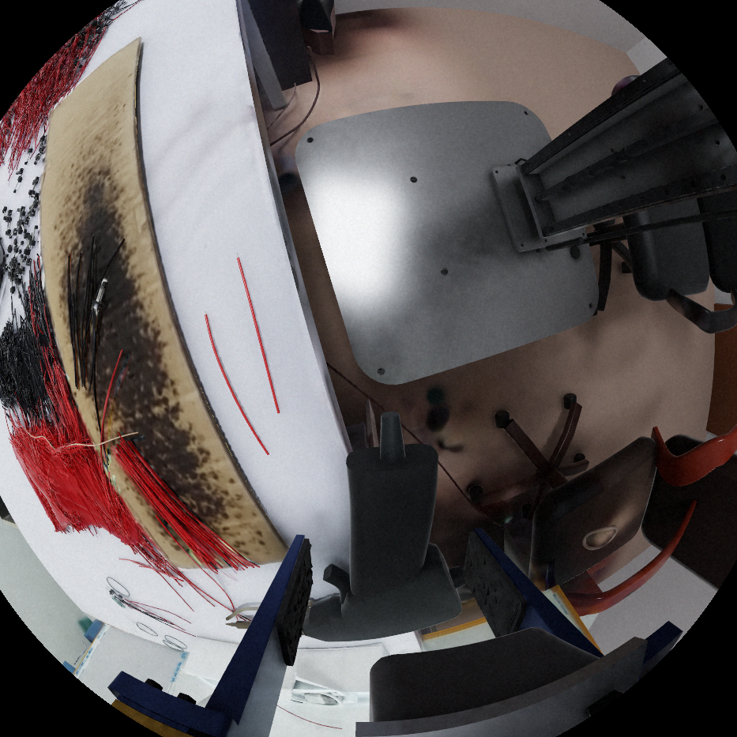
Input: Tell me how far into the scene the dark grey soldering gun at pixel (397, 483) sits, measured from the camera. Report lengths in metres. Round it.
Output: 0.12
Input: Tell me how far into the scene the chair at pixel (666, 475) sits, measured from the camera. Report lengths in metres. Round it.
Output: 0.43
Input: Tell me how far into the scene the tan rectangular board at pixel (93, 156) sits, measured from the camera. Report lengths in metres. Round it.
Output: 0.09
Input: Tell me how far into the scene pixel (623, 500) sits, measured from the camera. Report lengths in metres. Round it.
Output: 0.51
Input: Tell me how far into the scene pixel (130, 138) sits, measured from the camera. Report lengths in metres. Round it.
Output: 0.09
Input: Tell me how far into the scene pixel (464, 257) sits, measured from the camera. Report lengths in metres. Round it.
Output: 0.48
